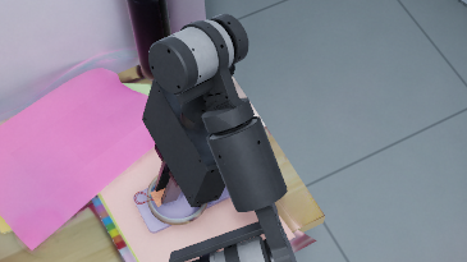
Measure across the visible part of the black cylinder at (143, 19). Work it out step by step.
Actual size ≈ 5.8 cm
Edges: (130, 22), (168, 15)
Size in pixels = sqrt((168 - 130)^2 + (22 - 15)^2) = 39 px
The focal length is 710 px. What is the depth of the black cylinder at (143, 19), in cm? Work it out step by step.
Depth = focal length * actual size / size in pixels = 710 * 5.8 / 39 = 105.6 cm
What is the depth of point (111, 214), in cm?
106.5
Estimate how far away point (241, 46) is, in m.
0.795
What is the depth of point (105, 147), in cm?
110.7
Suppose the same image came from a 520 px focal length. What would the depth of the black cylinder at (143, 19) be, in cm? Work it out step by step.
Depth = focal length * actual size / size in pixels = 520 * 5.8 / 39 = 77.3 cm
